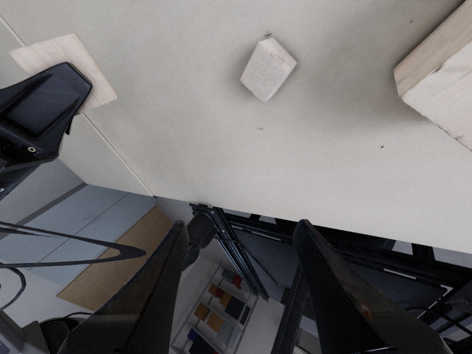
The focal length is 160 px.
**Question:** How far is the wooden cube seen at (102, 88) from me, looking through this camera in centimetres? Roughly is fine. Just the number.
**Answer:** 15

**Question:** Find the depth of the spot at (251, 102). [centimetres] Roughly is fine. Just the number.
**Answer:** 23

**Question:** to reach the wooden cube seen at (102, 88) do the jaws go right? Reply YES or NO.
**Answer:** NO.

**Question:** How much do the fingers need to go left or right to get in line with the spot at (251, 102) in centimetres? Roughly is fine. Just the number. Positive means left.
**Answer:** -2

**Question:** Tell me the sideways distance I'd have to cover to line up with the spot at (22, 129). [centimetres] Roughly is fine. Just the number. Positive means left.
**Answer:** +18

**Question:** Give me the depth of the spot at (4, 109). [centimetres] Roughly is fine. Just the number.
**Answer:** 12

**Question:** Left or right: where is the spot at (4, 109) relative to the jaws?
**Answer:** left

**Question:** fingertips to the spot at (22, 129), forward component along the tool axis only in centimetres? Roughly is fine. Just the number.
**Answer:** 6

